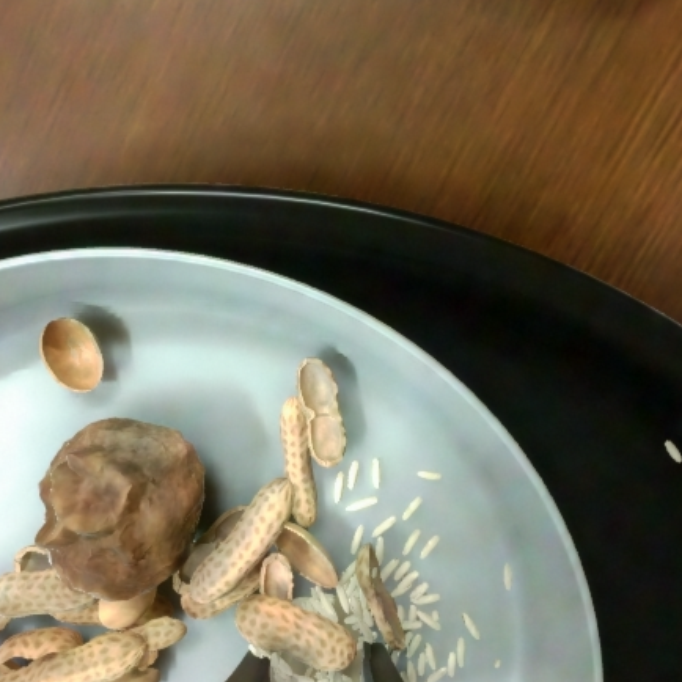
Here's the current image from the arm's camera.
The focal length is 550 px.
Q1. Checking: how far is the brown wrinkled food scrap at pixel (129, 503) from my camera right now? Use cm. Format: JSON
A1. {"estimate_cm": 10.7}

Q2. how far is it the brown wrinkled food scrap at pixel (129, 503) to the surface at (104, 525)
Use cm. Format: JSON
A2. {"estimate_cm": 0.6}

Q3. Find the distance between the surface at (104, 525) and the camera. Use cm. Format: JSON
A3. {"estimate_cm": 10.7}

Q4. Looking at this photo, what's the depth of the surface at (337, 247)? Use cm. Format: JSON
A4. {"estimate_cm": 10.3}

